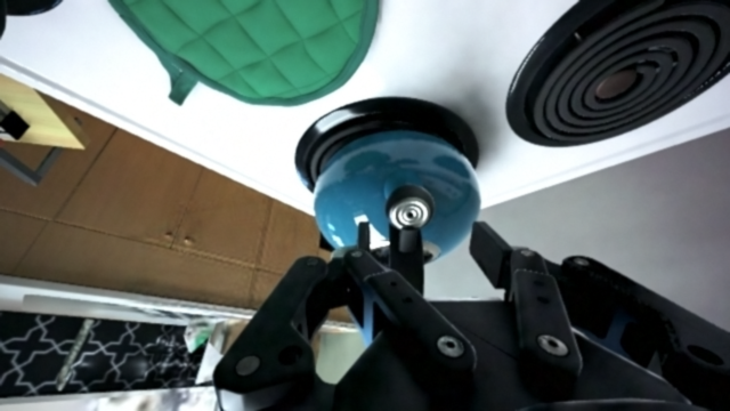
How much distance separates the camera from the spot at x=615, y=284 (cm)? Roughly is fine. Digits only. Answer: 10
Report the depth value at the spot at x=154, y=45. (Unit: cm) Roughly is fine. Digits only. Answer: 22
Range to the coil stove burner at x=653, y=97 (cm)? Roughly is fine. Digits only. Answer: 26
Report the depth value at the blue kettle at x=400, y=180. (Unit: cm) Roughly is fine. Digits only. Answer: 22
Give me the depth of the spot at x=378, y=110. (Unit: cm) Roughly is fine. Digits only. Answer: 28
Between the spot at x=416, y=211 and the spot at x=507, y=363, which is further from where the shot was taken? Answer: spot at x=416, y=211
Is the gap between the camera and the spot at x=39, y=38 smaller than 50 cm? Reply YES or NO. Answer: YES
